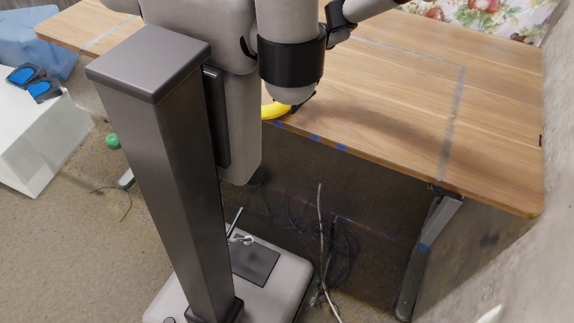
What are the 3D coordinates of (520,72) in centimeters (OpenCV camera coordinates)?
(72.0, -27.5, 112.6)

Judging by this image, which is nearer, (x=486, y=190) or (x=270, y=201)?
(x=486, y=190)

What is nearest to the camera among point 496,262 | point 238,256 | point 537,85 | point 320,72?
point 320,72

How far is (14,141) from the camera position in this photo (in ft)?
5.102

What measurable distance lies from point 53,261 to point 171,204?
1.261 metres

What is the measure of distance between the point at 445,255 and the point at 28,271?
5.503 ft

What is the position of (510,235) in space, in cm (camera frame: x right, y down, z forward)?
(55.2, 18.3, 90.0)

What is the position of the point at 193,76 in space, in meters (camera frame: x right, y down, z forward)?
(-0.127, -0.115, 0.496)

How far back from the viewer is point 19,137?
5.171 feet

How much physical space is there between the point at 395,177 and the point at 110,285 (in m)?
1.447

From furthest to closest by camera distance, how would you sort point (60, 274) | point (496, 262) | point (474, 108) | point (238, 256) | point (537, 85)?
point (60, 274)
point (238, 256)
point (537, 85)
point (474, 108)
point (496, 262)

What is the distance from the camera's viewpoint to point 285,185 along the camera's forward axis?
6.165 feet

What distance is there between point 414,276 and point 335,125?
959mm

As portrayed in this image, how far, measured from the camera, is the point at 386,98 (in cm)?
100.8

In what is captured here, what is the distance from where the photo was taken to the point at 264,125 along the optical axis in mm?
2148

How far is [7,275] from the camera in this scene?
1.501m

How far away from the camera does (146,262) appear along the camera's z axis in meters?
1.572

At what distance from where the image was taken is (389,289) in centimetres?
155.5

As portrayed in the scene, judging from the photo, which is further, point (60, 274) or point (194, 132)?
point (60, 274)

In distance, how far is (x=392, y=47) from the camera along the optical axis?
1.174 metres

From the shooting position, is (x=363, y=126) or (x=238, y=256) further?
(x=238, y=256)

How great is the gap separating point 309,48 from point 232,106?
0.181 m
